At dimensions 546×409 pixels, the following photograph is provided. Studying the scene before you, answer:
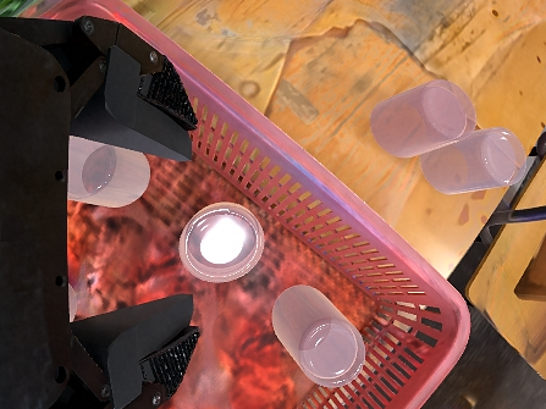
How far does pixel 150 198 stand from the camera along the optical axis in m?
0.30

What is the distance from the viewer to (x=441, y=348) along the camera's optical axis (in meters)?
0.24

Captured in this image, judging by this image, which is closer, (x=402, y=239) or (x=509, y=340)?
(x=402, y=239)

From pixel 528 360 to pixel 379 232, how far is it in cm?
58.9

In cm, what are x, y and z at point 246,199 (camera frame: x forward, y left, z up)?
(31.4, 2.3, 0.4)

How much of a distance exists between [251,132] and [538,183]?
611mm

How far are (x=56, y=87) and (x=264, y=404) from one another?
0.33 meters

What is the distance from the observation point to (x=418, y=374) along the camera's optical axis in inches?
9.46

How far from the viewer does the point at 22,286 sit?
0.207ft

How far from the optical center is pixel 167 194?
30.5 cm

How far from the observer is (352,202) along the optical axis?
219 mm

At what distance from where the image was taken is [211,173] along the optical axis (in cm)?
31.0

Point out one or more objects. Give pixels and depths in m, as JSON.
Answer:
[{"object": "translucent cup", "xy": [232, 231], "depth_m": 0.225}, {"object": "red plastic basket", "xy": [227, 402], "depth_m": 0.308}]

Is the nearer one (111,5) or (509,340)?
(111,5)

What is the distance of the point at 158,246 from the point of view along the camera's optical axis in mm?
303

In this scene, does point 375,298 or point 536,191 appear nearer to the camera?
point 375,298

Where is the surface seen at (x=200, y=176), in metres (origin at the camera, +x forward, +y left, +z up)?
(0.309, 0.062, 0.024)

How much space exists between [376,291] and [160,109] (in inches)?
9.70
